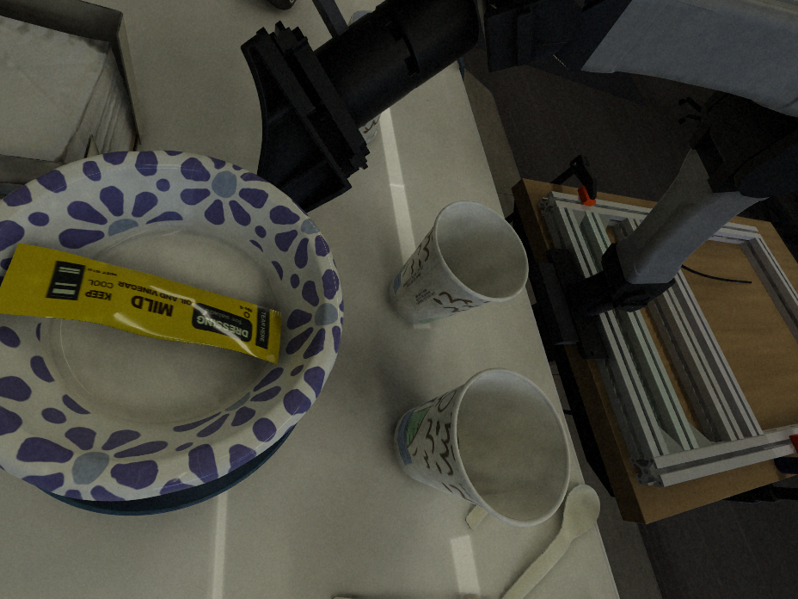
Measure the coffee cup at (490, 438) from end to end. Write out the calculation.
Real size ≈ 8.8 cm
Edges: (462, 499), (521, 374)
Size in pixels = √((521 − 462)² + (499 − 374)²) = 138 px
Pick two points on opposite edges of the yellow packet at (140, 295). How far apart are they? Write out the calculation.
Real size ≈ 2.8 cm
Edges: (134, 333), (145, 273)
Size in pixels = √((145 − 134)² + (333 − 273)²) = 61 px
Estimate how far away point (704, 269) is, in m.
0.876
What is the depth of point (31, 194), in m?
0.151
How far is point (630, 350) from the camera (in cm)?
64.2
